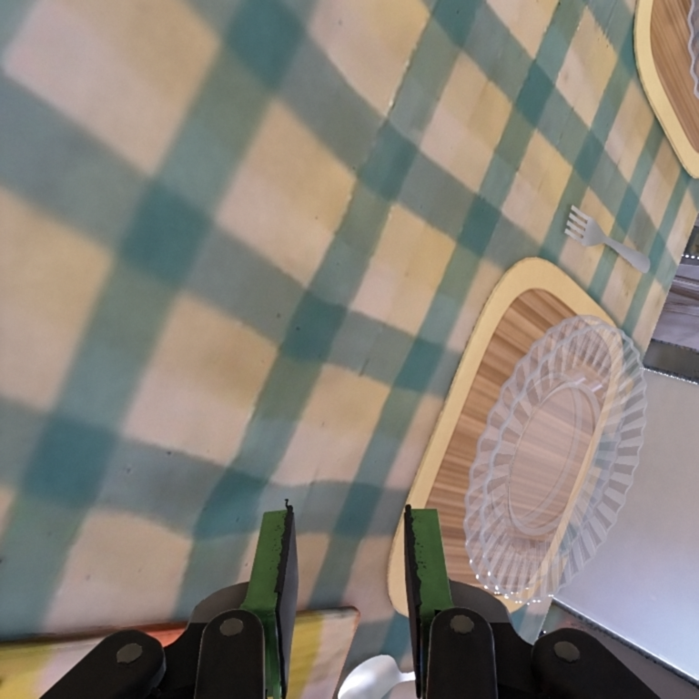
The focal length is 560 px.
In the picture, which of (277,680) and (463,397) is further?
(463,397)

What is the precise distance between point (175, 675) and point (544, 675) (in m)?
0.067

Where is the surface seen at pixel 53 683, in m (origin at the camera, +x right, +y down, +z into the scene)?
(-0.119, 0.134, 0.224)

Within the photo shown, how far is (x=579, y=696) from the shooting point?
9.3 centimetres

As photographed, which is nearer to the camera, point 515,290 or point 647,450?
point 515,290

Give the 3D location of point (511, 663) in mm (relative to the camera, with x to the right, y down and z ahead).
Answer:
(31, 59, 106)

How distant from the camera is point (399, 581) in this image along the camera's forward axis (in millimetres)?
376

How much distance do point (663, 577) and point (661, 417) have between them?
15.4cm

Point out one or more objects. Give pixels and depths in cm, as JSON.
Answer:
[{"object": "silver fork", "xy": [634, 257], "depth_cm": 49.8}, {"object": "silver spoon", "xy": [380, 670], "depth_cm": 38.6}]

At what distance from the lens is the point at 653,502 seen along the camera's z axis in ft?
1.809

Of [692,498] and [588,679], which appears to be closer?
[588,679]

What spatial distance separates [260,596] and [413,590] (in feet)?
0.108

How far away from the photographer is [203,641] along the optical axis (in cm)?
10.6

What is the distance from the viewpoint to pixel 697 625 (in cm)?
50.5

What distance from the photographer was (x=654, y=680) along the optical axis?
0.518 meters

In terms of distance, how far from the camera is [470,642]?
104mm

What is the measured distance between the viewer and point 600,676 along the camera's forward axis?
9.6cm
